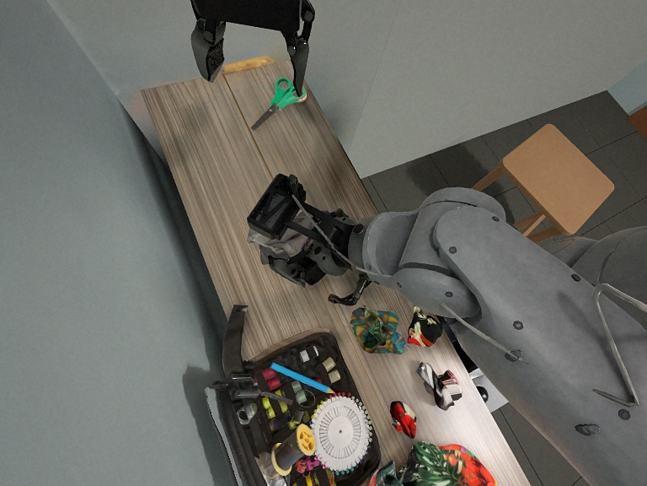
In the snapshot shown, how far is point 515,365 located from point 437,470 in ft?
0.934

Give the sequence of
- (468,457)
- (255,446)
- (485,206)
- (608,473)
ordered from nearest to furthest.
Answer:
(608,473)
(485,206)
(255,446)
(468,457)

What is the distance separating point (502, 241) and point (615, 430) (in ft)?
0.382

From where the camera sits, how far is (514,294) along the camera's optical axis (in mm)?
170

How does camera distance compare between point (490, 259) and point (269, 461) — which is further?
point (269, 461)

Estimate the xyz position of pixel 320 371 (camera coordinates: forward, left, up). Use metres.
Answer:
(0.372, 0.002, -0.177)

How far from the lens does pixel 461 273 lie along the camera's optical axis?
18.7 cm

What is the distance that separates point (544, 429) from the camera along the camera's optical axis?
0.583 feet

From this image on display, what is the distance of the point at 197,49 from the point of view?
0.264m

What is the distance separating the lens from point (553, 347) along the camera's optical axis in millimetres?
154

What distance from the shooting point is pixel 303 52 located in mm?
280

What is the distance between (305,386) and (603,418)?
0.304 meters

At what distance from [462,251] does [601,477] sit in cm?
15.3

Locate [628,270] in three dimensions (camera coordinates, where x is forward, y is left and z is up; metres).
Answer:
(0.267, -0.319, -0.029)

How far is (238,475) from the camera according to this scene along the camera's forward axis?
224 millimetres

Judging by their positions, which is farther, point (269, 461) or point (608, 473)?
point (269, 461)

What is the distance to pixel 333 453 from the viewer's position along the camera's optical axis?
33.2 cm
